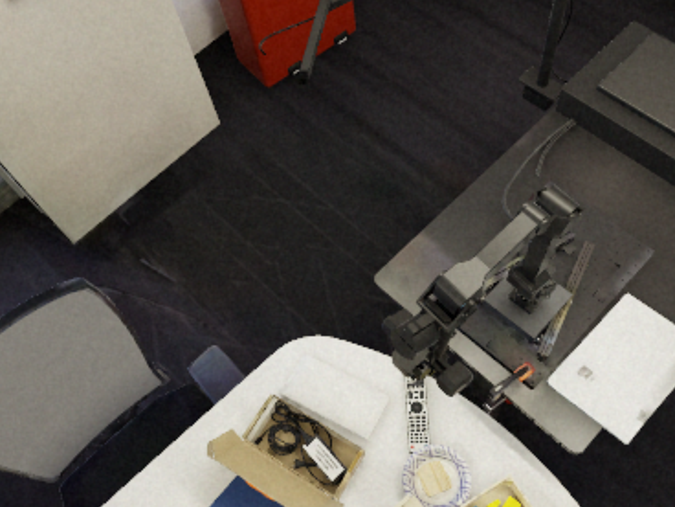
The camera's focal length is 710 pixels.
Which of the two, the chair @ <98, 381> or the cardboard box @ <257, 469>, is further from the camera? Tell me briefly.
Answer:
Depth comparison of the chair @ <98, 381> and the cardboard box @ <257, 469>: the farther is the chair.
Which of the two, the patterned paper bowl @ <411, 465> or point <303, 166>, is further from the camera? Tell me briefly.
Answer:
Depth comparison of the patterned paper bowl @ <411, 465> and point <303, 166>: the farther is point <303, 166>.
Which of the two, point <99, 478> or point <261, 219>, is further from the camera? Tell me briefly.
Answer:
Depth comparison of point <99, 478> and point <261, 219>: the farther is point <261, 219>.
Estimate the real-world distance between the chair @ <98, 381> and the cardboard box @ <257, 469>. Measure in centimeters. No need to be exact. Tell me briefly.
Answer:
The distance from the chair @ <98, 381> to the cardboard box @ <257, 469> is 52 cm.
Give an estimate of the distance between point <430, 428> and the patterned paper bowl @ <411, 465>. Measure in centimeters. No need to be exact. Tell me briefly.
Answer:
Straight-line distance, point <430, 428> to the patterned paper bowl @ <411, 465>: 11 cm.
